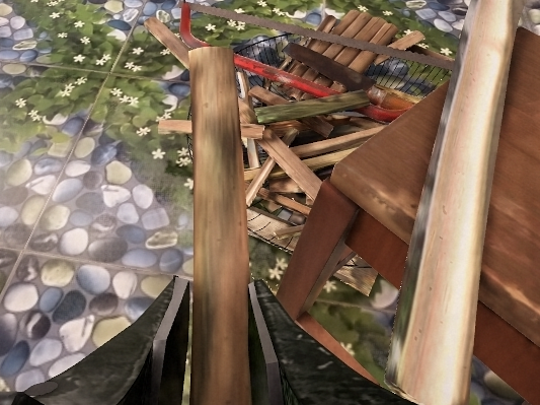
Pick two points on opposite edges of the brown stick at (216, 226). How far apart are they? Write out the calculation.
True size ≈ 1.8 cm
Edges: (193, 226), (247, 226)
Size in the image = 247 − 193 = 54 px
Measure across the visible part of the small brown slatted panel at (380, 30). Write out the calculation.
True size ≈ 18.0 cm
Edges: (325, 17), (423, 40)
Size in the image = √((423 − 325)² + (40 − 17)²) = 101 px
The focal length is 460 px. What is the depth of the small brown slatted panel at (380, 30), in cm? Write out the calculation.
Distance from the camera = focal length × true size ÷ size in the image = 460 × 18.0 ÷ 101 = 82.0 cm
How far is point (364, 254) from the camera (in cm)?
31.7
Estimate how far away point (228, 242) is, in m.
0.153
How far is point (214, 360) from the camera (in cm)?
13.7
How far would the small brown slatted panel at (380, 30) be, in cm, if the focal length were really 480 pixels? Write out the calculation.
Distance from the camera = focal length × true size ÷ size in the image = 480 × 18.0 ÷ 101 = 85.5 cm
